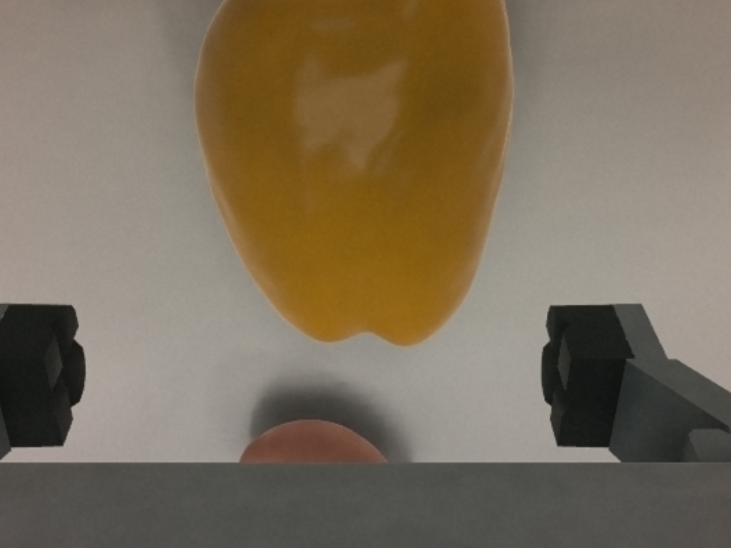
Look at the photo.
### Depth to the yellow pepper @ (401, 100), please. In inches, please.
Its depth is about 7 inches.

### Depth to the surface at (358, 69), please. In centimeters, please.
19 centimeters or so.

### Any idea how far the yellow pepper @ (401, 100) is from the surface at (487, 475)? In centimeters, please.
Straight line: 10 centimeters.

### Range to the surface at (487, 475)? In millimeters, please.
108 millimeters from the camera.

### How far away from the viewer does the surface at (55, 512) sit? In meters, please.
0.10 meters from the camera.

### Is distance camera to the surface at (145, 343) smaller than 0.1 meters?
No

